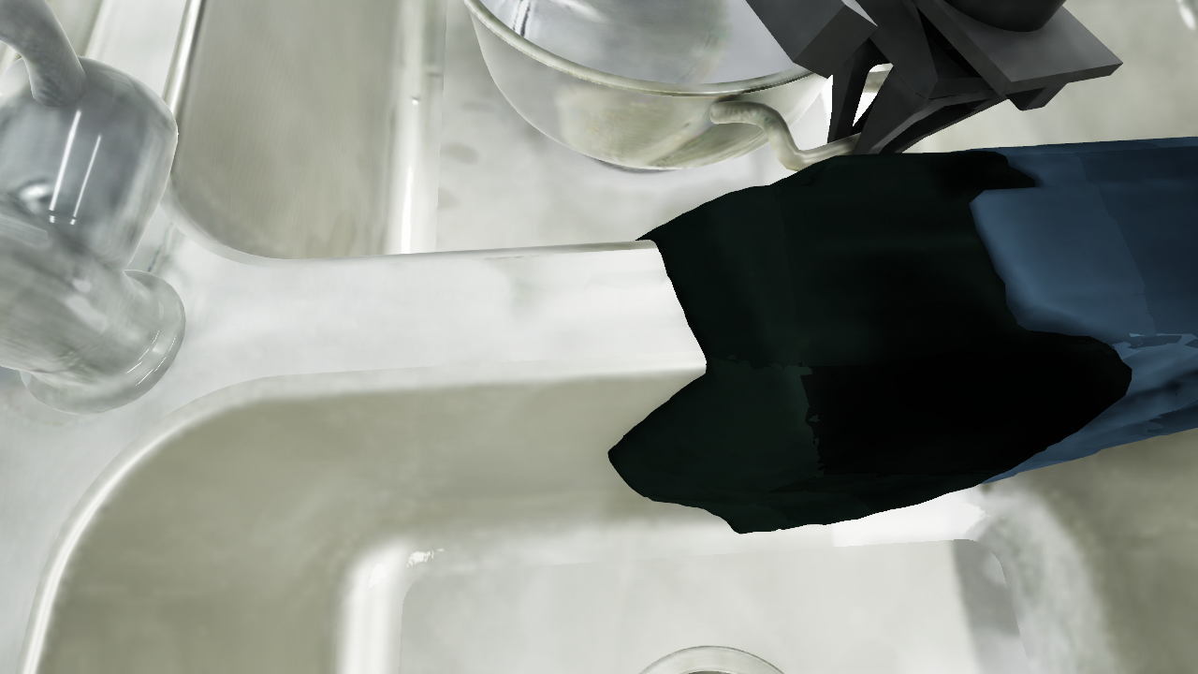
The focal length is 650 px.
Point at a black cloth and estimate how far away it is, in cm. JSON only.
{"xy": [843, 307], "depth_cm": 16.8}
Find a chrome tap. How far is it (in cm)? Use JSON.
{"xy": [92, 329], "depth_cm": 16.6}
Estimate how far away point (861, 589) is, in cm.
32.2
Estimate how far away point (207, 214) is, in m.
0.24
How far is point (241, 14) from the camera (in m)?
0.28
